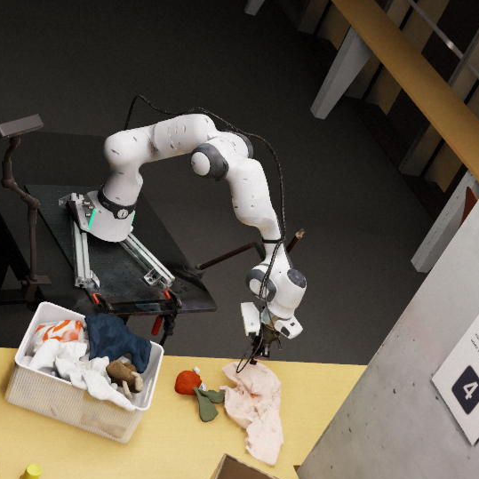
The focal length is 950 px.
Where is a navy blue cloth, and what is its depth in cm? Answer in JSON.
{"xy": [99, 329], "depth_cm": 273.5}
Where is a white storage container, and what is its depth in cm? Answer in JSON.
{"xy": [71, 400], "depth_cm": 257.3}
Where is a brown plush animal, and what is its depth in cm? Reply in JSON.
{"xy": [124, 376], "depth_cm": 257.6}
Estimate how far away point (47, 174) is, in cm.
337.1
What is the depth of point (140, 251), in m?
3.164
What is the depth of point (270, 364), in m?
3.225
